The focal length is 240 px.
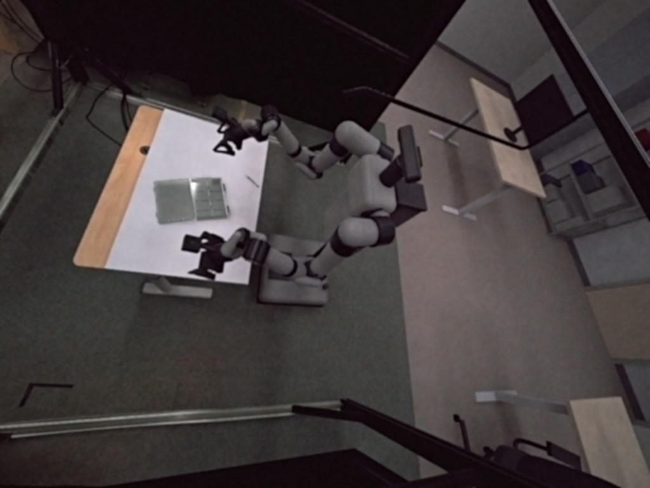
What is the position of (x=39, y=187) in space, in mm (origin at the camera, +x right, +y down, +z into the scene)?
(-1687, -331, 1423)

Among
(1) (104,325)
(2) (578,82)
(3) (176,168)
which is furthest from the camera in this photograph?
(1) (104,325)

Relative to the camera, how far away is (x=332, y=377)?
5.591ft

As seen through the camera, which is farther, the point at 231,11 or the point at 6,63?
the point at 6,63

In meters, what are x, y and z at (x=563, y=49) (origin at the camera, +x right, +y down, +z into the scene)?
(0.756, -0.613, 0.763)

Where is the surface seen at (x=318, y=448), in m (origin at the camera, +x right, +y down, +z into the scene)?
(-0.038, 1.291, 1.521)

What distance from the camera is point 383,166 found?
0.78 meters

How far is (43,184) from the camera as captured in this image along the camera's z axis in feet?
4.71

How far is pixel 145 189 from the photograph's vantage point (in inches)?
39.58

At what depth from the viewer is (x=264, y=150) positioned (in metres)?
1.31

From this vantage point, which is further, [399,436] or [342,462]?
[342,462]

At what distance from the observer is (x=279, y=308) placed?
1724mm

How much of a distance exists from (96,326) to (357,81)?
7.527ft

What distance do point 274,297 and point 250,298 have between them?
23.2cm

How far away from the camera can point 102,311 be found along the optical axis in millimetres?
1343

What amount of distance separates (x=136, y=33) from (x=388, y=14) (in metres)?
1.63

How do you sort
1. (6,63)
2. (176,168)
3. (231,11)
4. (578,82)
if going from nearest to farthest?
1. (578,82)
2. (176,168)
3. (231,11)
4. (6,63)

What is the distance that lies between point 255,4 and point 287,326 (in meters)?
2.01

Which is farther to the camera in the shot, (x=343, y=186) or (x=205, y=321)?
(x=343, y=186)

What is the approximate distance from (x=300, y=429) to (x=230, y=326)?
782 mm

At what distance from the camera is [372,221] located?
2.322 ft

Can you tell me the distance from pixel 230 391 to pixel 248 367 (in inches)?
6.06

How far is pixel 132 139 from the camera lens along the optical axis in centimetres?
107.7
